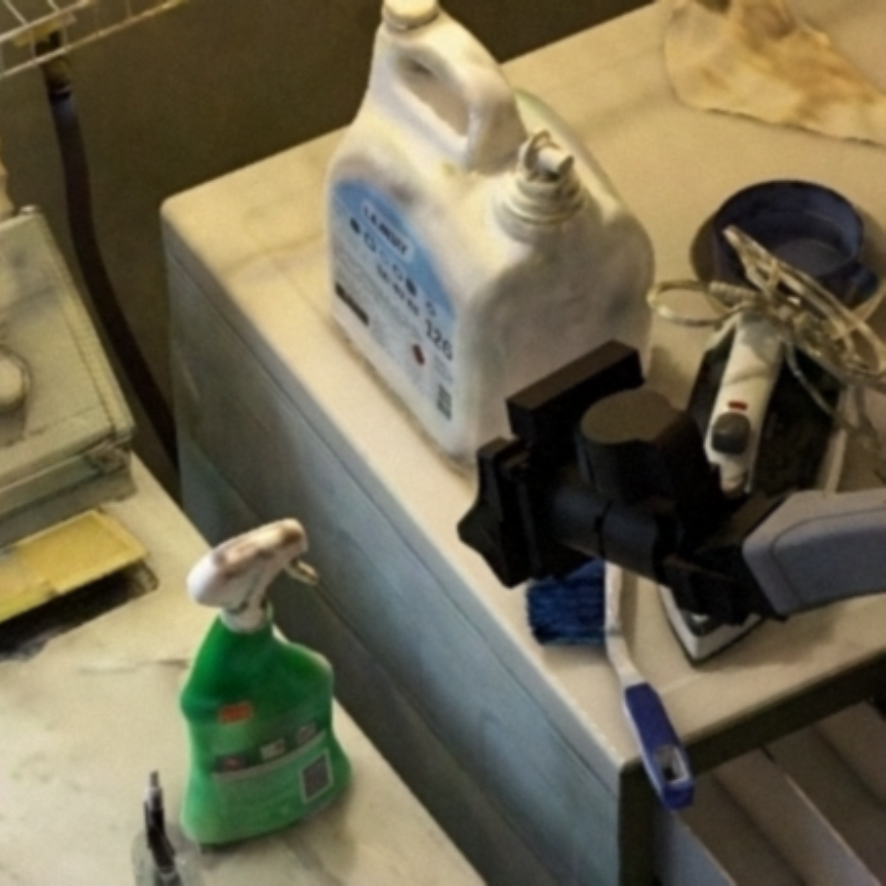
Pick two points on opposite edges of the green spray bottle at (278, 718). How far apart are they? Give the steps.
Physical size ≈ 10.2 cm
Endpoints: (188, 736), (332, 708)
Size in the image = √((332 - 188)² + (736 - 708)²) = 147 px
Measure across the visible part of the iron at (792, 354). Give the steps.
Physical size ≈ 13.2 cm
Endpoints: (687, 404), (861, 322)
Size in the image = √((861 - 687)² + (404 - 322)²) = 192 px
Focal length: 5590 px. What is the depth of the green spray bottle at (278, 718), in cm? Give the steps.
Distance from the camera = focal length × physical size / size in the image = 5590 × 10.2 / 147 = 387.9 cm
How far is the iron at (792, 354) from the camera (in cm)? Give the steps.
Distance from the camera = focal length × physical size / size in the image = 5590 × 13.2 / 192 = 384.3 cm
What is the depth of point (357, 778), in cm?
379.7
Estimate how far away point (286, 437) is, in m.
4.040
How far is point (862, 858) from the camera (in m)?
3.767
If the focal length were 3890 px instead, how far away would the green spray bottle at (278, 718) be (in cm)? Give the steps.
Distance from the camera = focal length × physical size / size in the image = 3890 × 10.2 / 147 = 269.9 cm
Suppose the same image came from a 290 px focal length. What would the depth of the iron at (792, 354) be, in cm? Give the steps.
Distance from the camera = focal length × physical size / size in the image = 290 × 13.2 / 192 = 19.9 cm
